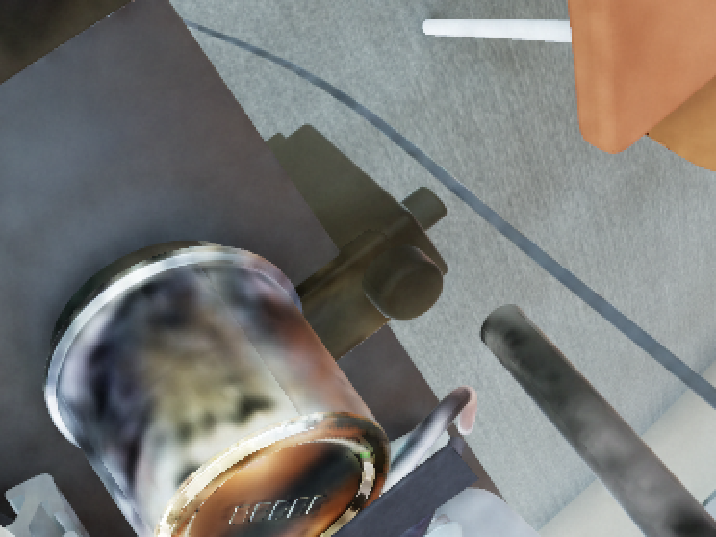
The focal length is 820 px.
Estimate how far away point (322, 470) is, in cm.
17.0
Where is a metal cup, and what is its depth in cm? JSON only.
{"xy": [208, 366], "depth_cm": 17.2}
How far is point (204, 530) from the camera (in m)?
0.16
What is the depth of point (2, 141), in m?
0.18
